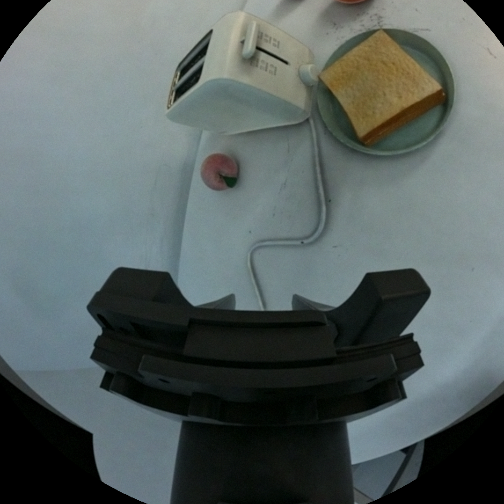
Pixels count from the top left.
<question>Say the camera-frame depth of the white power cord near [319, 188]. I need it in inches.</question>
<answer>10.2</answer>
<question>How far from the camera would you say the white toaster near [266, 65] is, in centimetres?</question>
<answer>18.9</answer>
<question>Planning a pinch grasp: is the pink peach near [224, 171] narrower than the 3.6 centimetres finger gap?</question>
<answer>Nope</answer>
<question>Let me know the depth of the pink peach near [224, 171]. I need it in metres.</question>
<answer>0.386</answer>
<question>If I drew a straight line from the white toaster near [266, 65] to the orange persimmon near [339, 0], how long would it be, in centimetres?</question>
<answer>21.0</answer>
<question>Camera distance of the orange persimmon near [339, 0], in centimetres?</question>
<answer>17.4</answer>
